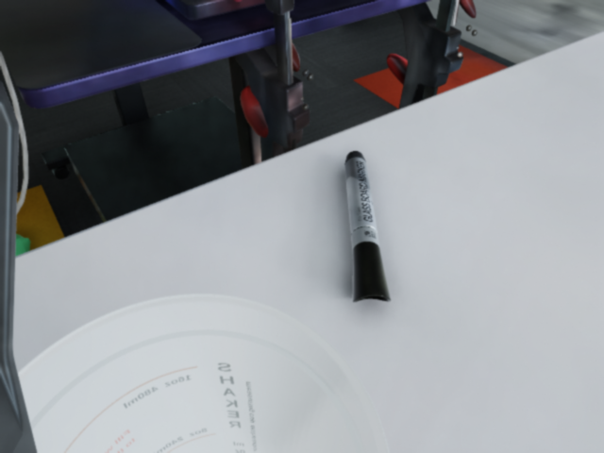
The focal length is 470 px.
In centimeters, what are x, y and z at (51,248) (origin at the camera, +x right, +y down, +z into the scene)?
(-15.7, 1.4, 29.7)

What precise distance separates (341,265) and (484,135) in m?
0.185

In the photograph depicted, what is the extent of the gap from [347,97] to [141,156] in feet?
2.946

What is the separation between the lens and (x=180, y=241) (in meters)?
0.300

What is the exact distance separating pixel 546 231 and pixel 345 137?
0.163m

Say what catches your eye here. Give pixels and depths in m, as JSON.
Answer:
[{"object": "marker", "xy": [357, 176], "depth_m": 0.318}]

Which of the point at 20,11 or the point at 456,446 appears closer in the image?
the point at 456,446

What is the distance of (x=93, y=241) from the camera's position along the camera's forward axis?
0.988 ft

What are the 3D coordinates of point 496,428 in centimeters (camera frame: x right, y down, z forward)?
(8.8, 9.2, 21.4)

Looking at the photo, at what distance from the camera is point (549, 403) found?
223 mm

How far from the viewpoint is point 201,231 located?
0.306 m

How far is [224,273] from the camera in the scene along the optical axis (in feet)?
0.923

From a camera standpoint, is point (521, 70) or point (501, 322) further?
point (521, 70)

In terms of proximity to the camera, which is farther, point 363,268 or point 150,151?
point 150,151

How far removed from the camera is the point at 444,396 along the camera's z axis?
225mm

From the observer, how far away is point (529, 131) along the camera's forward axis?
0.385 m

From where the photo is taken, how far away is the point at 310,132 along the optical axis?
1.688 m

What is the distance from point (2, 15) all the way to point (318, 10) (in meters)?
0.290
